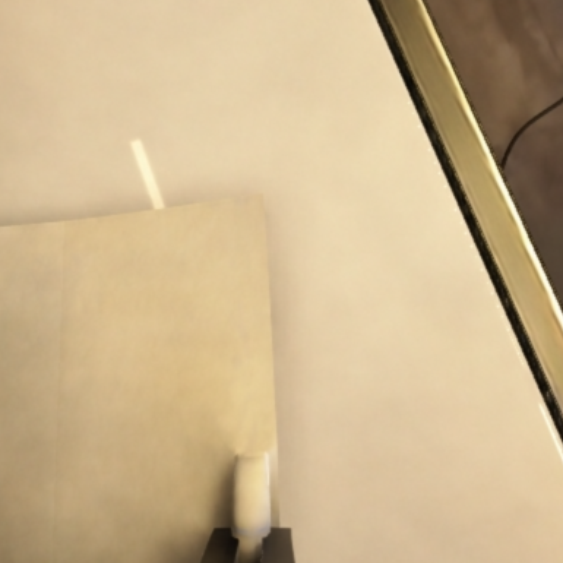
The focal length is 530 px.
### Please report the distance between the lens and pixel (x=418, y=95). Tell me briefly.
Looks like 24.3 centimeters.

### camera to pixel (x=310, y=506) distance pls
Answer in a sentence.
It's about 17.2 centimeters away.

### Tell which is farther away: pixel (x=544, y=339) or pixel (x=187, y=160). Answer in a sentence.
Pixel (x=544, y=339) is further.

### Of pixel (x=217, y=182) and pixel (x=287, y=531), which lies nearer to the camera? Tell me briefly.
Pixel (x=287, y=531), it seems.

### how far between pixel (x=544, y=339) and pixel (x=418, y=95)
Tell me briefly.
About 12.1 centimeters.

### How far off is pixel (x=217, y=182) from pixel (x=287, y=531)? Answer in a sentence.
I'd say 11.4 centimeters.

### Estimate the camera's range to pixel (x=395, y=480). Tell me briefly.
Depth: 17.4 centimeters.

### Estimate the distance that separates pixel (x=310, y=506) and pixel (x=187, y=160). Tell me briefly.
Roughly 12.4 centimeters.

